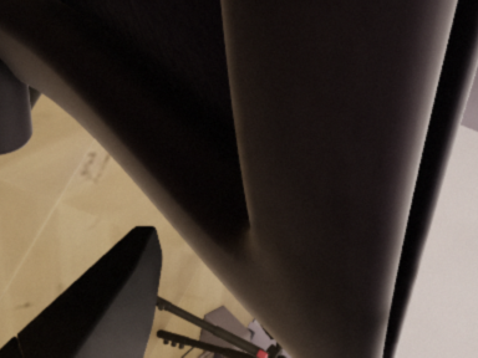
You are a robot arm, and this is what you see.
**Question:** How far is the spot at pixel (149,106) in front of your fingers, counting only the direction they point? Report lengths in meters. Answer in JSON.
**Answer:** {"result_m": 0.061}

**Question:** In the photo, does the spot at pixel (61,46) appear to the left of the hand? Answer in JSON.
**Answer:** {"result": true}

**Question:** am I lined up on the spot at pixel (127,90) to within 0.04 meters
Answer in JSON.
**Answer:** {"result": false}

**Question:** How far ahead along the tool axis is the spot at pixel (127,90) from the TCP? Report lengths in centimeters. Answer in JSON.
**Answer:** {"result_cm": 6.9}

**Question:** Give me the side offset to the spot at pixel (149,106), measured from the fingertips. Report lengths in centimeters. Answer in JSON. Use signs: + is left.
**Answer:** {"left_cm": 5.0}

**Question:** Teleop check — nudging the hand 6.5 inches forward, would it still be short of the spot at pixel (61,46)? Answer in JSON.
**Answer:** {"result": false}

